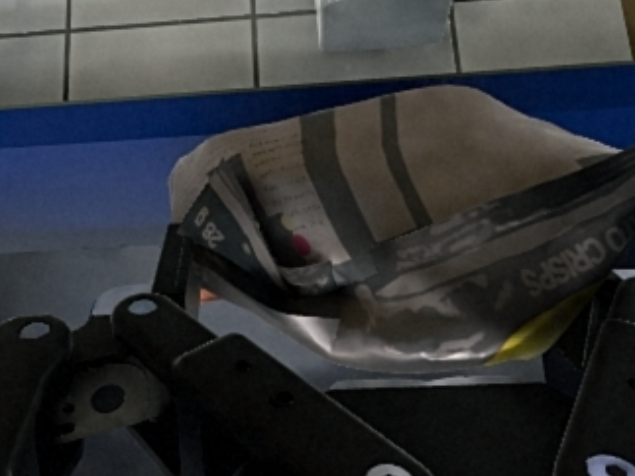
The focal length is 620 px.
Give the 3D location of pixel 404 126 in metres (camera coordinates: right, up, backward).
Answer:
(0.018, 0.026, -0.139)

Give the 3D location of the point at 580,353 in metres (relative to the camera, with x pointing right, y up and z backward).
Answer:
(0.052, -0.022, -0.137)

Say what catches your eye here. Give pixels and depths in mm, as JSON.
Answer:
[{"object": "sachet", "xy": [370, 268], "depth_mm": 139}]

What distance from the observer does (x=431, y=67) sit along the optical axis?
62.6 cm

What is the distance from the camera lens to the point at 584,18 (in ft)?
2.087

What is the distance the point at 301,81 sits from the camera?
2.035ft

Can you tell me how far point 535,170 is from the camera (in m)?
0.125

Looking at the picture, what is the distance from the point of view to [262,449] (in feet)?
0.267

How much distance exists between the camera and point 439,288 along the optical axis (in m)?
0.132

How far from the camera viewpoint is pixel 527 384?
102mm

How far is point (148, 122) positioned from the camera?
9.95 inches
